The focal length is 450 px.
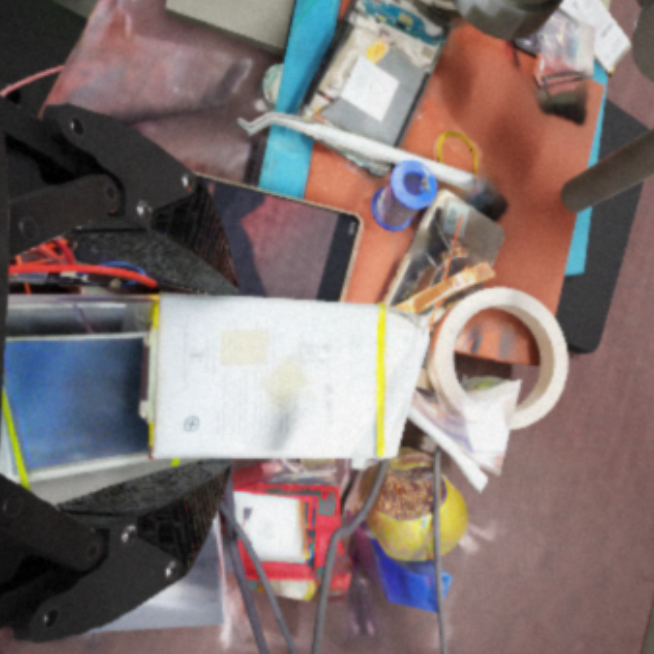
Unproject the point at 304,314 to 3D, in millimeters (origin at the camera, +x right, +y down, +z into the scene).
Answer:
(-5, -3, 198)

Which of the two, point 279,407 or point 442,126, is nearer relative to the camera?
point 279,407

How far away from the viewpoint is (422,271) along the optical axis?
0.322m

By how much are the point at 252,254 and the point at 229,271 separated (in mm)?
127

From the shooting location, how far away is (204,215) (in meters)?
0.160

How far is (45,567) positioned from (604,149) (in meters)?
0.485

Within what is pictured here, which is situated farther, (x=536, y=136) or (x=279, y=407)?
(x=536, y=136)

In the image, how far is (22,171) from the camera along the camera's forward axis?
109 mm

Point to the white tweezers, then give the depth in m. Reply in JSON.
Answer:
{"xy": [366, 148], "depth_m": 0.318}

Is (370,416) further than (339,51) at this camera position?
No

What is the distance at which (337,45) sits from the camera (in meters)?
0.336

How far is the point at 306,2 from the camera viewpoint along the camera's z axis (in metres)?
0.357

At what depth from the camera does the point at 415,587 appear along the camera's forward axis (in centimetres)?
27.8

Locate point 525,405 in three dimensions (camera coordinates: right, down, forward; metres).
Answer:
(0.152, 0.060, 0.312)

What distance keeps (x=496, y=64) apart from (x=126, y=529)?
40.2cm

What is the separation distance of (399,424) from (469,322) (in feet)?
0.542

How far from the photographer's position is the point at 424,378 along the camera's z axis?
1.017 ft

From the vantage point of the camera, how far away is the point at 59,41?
2.797 feet
